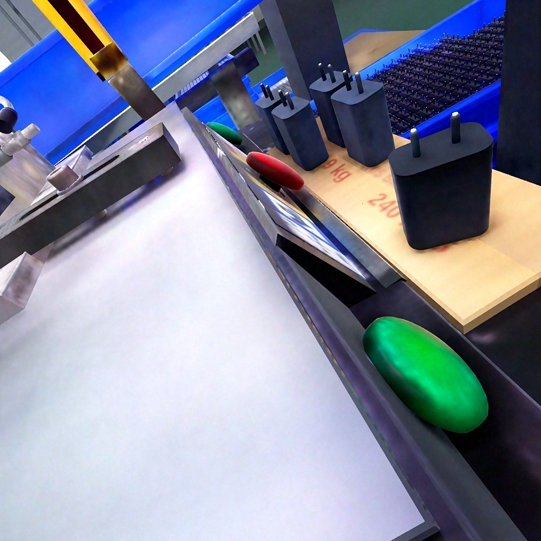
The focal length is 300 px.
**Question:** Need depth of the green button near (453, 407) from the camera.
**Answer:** 7.3 cm

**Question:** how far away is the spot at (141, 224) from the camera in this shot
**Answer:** 13.8 cm

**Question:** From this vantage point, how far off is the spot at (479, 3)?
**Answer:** 77.1 cm

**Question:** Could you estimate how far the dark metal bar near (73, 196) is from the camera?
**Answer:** 14.9 cm

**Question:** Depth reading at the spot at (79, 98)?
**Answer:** 37.1 cm

